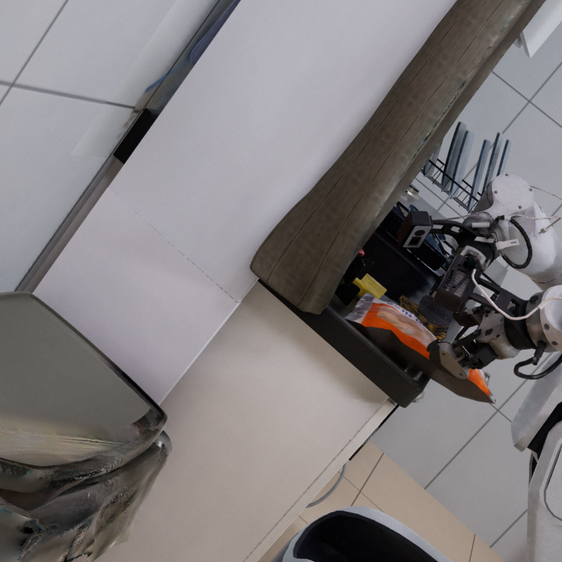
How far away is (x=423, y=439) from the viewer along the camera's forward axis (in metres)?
3.205

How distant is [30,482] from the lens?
35.23 inches

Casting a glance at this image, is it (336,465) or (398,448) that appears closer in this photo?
(336,465)

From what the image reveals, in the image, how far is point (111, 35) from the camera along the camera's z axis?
1.022 m

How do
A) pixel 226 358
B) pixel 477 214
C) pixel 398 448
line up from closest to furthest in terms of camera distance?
1. pixel 226 358
2. pixel 477 214
3. pixel 398 448

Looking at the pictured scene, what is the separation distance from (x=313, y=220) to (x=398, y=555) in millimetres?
1004

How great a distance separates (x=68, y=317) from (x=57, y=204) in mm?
166

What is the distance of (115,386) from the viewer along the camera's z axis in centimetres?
113.7

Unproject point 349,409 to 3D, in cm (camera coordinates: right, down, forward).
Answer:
(9.3, 17.6, 121.2)

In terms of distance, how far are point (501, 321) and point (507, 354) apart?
0.042 m

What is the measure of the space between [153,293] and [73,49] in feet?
1.241

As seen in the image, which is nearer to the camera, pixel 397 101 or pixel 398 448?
pixel 397 101

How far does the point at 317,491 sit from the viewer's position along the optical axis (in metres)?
1.238

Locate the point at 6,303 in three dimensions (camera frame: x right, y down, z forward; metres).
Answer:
(-0.347, 0.029, 1.134)

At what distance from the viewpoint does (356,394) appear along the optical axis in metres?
1.207

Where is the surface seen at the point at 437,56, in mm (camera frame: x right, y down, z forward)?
(180, -259, 1026)

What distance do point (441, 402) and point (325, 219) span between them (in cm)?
219.7

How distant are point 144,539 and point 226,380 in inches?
11.10

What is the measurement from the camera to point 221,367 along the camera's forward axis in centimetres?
126.0

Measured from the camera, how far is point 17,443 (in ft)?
2.973

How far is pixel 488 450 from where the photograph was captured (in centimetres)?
314.2

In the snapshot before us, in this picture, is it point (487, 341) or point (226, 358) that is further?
point (226, 358)

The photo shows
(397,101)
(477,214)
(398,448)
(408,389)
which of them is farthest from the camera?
(398,448)
